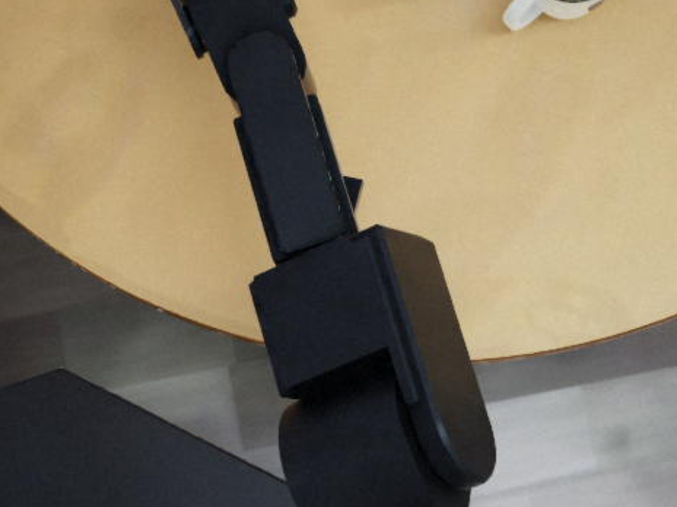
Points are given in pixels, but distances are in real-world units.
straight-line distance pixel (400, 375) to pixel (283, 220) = 0.13 metres
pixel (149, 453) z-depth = 1.95 metres
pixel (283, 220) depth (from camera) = 1.24 metres
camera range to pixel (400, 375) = 1.18 metres
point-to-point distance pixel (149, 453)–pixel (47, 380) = 0.13 metres
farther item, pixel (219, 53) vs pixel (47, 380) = Pixel (47, 380)
